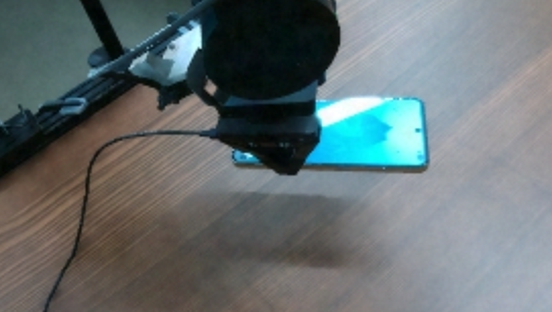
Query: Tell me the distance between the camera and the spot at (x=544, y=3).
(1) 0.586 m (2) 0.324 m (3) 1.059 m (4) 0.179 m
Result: (1) 0.586 m
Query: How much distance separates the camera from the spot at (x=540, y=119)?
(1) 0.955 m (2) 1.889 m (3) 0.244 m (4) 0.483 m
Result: (4) 0.483 m
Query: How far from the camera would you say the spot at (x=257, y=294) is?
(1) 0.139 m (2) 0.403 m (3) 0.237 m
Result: (2) 0.403 m
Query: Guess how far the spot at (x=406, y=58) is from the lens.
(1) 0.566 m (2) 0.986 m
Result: (1) 0.566 m
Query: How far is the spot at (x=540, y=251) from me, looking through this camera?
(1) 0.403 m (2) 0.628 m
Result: (1) 0.403 m
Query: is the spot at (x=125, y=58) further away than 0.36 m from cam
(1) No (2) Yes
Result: (1) No
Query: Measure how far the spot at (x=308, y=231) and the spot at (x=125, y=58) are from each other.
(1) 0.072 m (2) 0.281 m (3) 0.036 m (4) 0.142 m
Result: (2) 0.281 m
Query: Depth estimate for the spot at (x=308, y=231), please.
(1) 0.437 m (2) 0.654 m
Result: (1) 0.437 m
